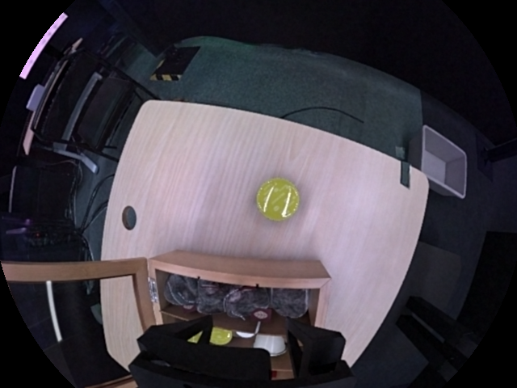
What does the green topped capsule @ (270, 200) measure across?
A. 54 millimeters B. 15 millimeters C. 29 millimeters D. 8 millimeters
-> A. 54 millimeters
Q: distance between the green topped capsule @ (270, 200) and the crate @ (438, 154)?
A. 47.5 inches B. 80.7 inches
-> A. 47.5 inches
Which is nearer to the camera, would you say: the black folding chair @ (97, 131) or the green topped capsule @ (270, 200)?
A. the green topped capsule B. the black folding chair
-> A. the green topped capsule
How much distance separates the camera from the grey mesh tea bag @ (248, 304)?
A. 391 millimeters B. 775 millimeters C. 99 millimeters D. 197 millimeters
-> D. 197 millimeters
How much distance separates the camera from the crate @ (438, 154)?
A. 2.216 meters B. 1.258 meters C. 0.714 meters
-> C. 0.714 meters
